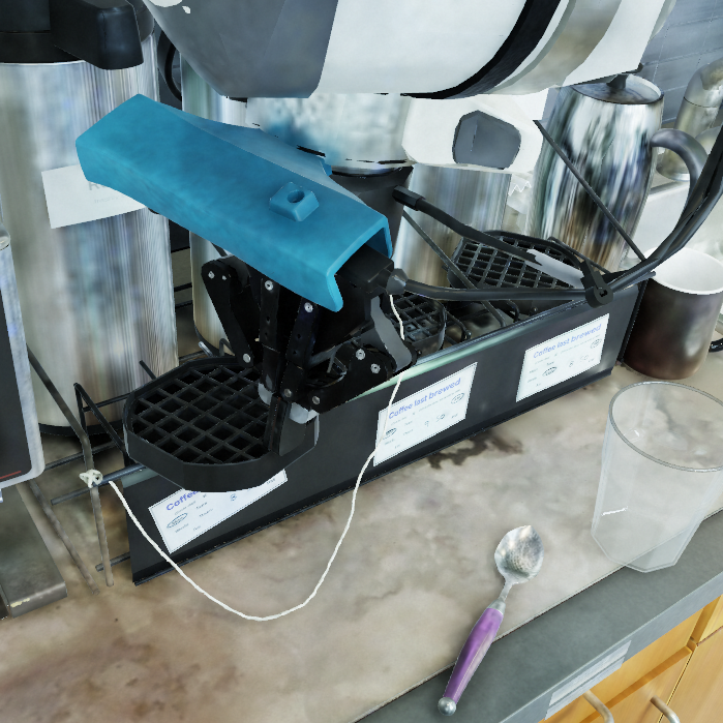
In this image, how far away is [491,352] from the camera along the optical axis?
72.2 cm

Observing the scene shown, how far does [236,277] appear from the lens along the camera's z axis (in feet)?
1.599

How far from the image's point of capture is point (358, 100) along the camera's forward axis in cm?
37.8

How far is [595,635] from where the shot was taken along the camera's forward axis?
2.051ft

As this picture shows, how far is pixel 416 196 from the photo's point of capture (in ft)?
1.348

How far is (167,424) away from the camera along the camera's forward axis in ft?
1.837

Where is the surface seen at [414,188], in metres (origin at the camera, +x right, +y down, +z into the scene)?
(0.047, -0.152, 0.827)

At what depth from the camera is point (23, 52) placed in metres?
0.554

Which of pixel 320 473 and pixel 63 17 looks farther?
pixel 320 473

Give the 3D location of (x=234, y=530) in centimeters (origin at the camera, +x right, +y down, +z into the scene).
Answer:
(-8.9, 11.9, 65.7)

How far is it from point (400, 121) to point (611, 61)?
4.01 inches

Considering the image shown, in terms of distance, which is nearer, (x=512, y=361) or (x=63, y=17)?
(x=63, y=17)

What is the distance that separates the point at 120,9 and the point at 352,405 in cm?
29.0

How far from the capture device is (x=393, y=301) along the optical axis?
2.416ft

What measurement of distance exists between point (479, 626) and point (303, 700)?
124 millimetres

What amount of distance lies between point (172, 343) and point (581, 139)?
16.22 inches
